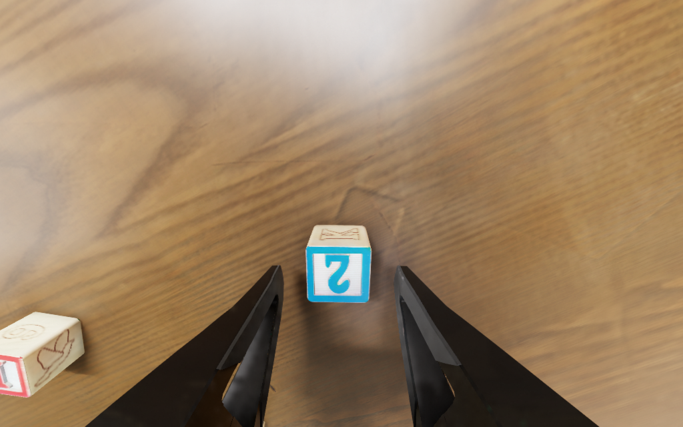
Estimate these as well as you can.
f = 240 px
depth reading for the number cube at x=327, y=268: 113 mm
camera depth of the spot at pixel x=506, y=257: 142 mm
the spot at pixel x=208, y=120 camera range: 123 mm
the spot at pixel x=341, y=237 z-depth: 118 mm
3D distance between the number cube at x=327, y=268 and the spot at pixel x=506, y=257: 108 mm
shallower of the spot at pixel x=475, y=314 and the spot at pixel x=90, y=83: the spot at pixel x=90, y=83
